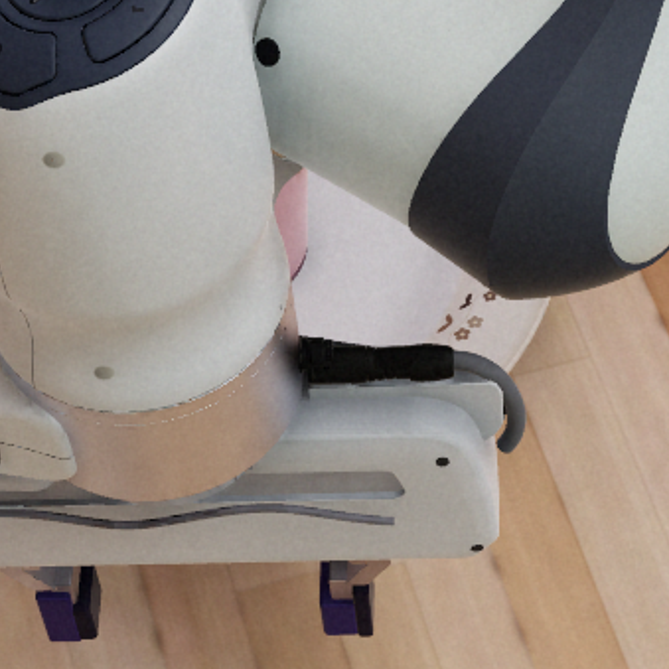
please estimate depth for point <462, 450>
Give it in centimetres. Answer: 75.1 centimetres
What's the z-distance of point <62, 606> from the camera? Give it in centimetres. Answer: 84.2 centimetres
How far does point <379, 160> lie from the point of view of this shot? Give it in centimetres. Answer: 66.3 centimetres
So how far is point <462, 450> from point <107, 482>? Give it in centimetres. Answer: 10.8 centimetres
Determine whether point <196, 585> is positioned at a distance of less than 60 centimetres from the camera. Answer: Nope
What's the z-distance of point <107, 482> from the camera? Give it in centimetres. Answer: 72.4 centimetres
